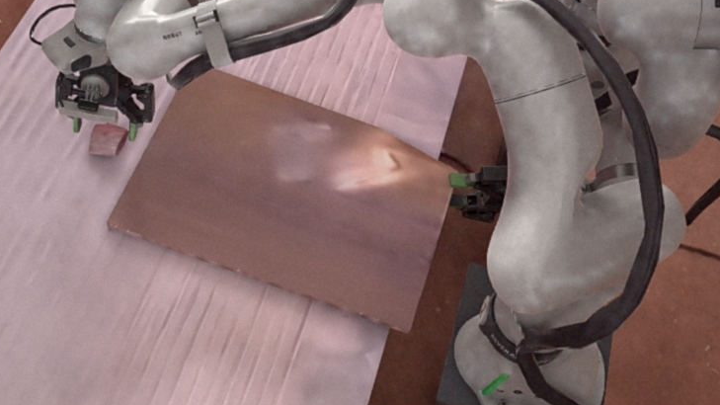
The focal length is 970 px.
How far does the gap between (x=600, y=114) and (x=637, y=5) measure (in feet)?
1.830

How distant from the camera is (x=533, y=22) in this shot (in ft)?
3.572

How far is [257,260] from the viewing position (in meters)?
1.456

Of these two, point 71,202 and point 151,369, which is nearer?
point 151,369

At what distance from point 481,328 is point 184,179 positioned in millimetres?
514

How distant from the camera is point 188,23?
118.6cm

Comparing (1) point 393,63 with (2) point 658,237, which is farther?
(1) point 393,63

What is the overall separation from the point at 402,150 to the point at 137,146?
43.4 centimetres

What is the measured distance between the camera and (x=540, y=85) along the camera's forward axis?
3.580 feet

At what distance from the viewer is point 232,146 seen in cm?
155.7

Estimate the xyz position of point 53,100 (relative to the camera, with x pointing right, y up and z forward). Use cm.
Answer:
(-49.8, 16.6, 155.4)

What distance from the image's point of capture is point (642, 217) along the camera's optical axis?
1134 mm

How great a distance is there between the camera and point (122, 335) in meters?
1.365

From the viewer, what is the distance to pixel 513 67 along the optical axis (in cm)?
109.7

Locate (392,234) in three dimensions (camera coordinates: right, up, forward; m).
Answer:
(0.051, -0.050, 1.525)

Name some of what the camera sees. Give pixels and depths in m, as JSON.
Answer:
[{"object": "brown wooden board", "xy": [234, 205], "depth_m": 1.499}]

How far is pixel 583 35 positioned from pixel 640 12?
0.198 m

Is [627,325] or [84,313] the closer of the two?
[84,313]
